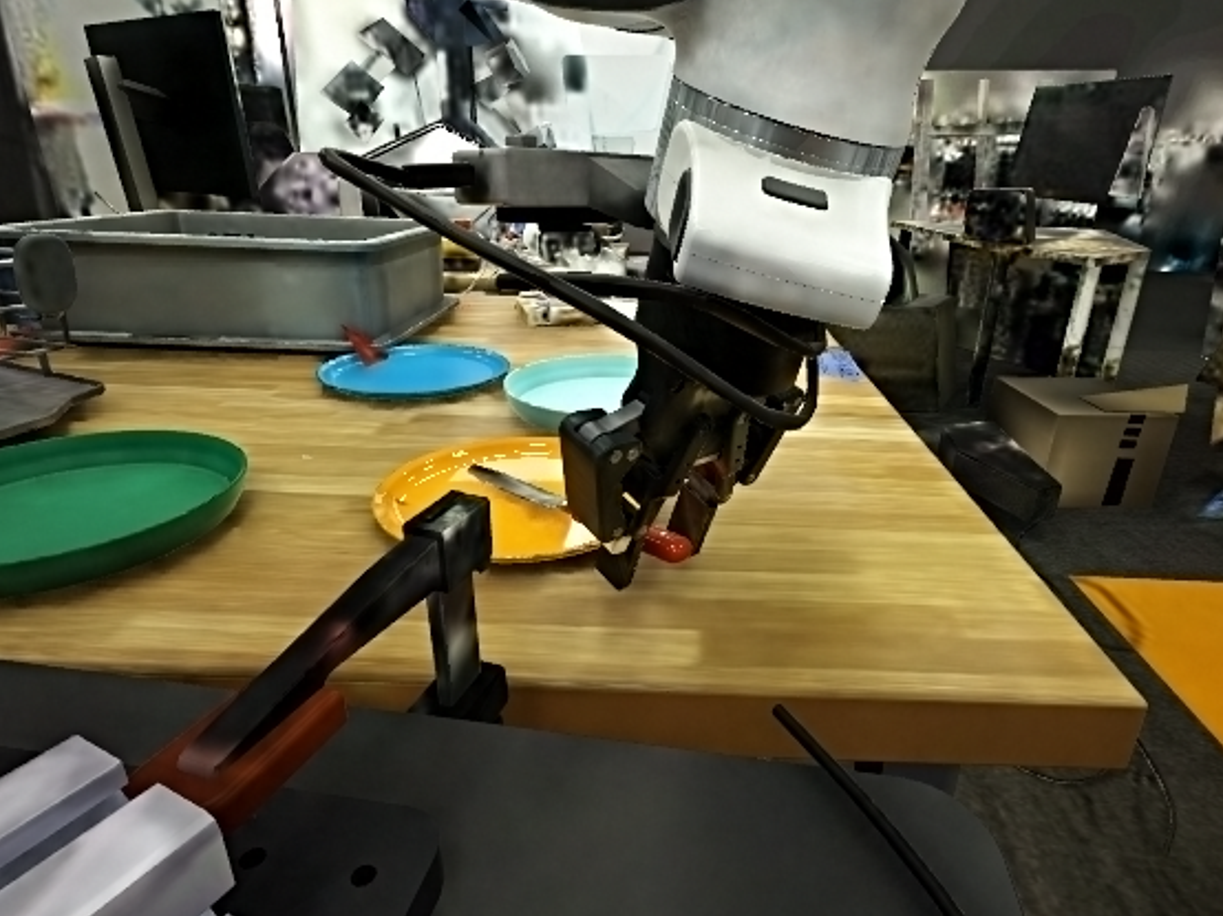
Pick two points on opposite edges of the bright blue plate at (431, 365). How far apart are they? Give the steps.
Actual size: about 17.7 cm
Opposite edges: (315, 371), (507, 371)
Size in pixels = 507 - 315 = 192 px
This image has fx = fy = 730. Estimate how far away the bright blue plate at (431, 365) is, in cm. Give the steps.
Depth = focal length * actual size / size in pixels = 730 * 17.7 / 192 = 67.3 cm
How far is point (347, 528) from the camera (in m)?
0.424
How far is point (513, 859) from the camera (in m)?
0.175
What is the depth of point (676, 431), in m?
0.312
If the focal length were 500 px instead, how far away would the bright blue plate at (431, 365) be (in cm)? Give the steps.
Depth = focal length * actual size / size in pixels = 500 * 17.7 / 192 = 46.1 cm
